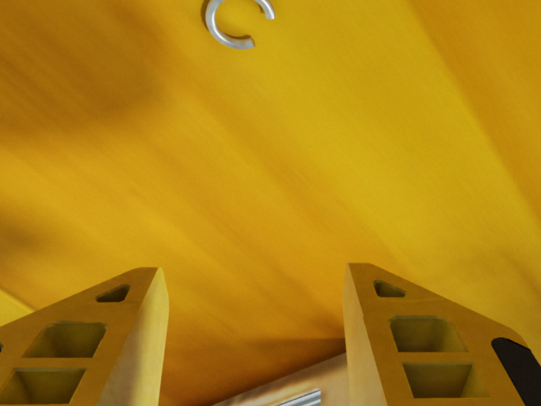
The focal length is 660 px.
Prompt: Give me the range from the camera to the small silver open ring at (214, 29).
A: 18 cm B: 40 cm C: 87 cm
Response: A: 18 cm

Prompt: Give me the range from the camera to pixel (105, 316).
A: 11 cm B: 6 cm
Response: A: 11 cm

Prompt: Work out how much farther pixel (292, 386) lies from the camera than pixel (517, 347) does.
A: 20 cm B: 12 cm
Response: A: 20 cm

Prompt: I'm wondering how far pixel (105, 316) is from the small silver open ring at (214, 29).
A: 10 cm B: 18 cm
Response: A: 10 cm

